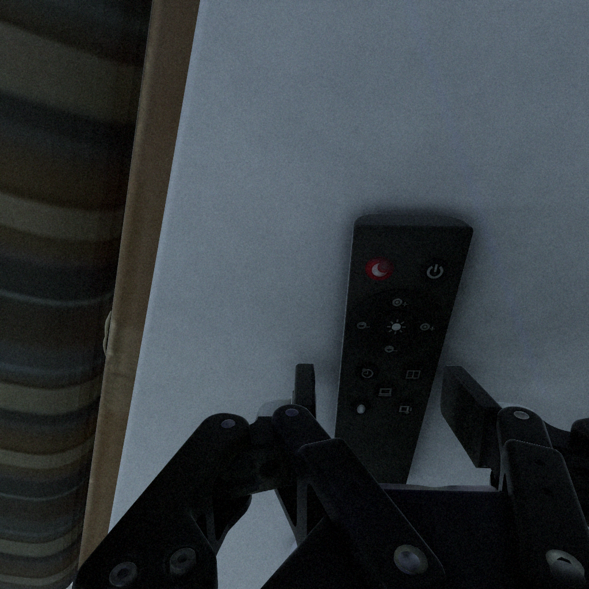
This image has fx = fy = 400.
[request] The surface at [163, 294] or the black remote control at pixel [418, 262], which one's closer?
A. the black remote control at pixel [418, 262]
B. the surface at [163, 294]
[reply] A.
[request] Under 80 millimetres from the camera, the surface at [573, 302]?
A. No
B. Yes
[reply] A.
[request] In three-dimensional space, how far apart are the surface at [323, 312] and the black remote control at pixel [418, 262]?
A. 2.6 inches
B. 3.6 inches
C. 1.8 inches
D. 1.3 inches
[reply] C.
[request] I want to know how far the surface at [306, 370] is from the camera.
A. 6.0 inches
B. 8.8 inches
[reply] A.
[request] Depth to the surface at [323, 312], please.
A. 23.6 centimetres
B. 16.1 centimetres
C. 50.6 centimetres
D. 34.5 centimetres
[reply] B.
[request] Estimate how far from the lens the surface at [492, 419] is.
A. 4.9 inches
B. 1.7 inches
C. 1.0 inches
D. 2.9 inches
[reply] A.
